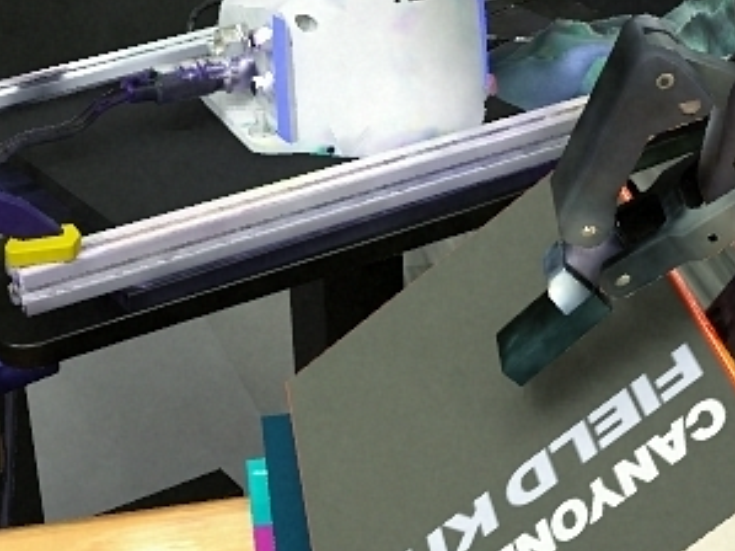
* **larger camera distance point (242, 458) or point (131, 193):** point (242, 458)
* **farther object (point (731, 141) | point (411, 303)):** point (411, 303)
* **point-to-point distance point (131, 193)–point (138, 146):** 7.3 centimetres
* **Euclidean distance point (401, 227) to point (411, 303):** 45.4 centimetres
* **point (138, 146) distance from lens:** 114.3 centimetres
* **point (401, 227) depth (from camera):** 108.8 centimetres
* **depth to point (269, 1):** 112.9 centimetres
